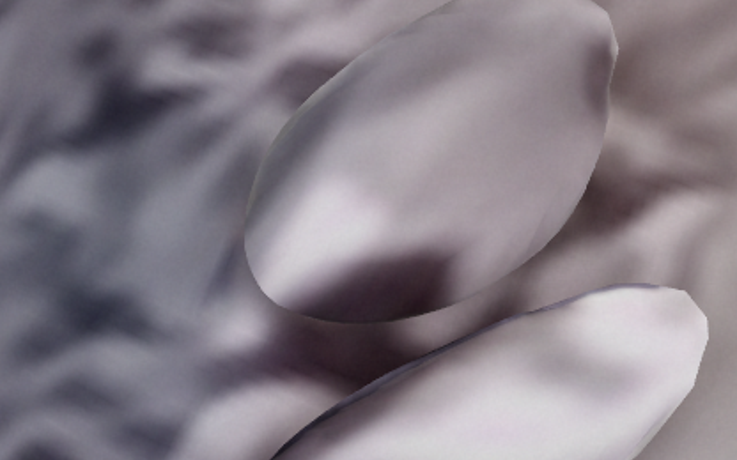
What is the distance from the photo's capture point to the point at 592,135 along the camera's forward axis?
0.075m

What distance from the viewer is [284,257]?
79mm

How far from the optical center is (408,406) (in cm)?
6.7

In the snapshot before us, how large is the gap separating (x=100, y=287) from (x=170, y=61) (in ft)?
0.131

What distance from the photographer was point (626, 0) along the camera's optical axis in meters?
0.097

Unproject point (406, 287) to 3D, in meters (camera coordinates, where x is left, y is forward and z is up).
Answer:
(-0.004, 0.076, -0.008)

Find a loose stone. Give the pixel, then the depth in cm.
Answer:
(433, 430), 6.6 cm

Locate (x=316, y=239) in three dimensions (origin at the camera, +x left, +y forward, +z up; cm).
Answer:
(0.7, 7.7, -0.2)

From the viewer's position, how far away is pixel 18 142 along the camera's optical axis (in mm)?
104

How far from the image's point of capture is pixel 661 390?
6.5 cm

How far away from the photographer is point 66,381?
0.085 m

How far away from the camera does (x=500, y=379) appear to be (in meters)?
0.066
